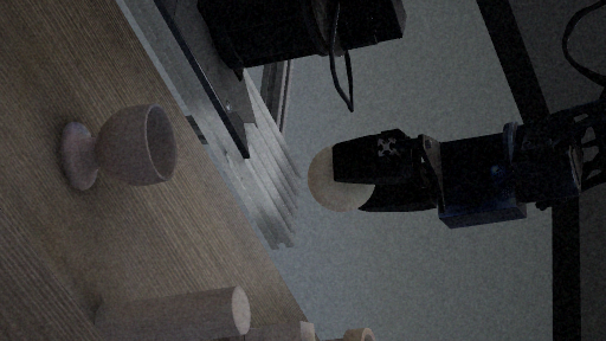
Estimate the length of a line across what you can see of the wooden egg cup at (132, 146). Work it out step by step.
Real size ≈ 7.3 cm
Edges: (61, 161), (176, 138)
Size in pixels = √((176 − 61)² + (161 − 138)²) = 117 px
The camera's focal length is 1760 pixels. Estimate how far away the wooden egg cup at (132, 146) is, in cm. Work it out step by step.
Distance = focal length × real size / size in pixels = 1760 × 7.3 / 117 = 109.8 cm
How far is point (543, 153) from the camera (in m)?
1.009
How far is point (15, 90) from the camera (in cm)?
102.2
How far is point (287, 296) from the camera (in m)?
1.415
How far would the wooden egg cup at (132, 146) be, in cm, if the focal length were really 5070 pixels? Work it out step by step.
Distance = focal length × real size / size in pixels = 5070 × 7.3 / 117 = 316.3 cm
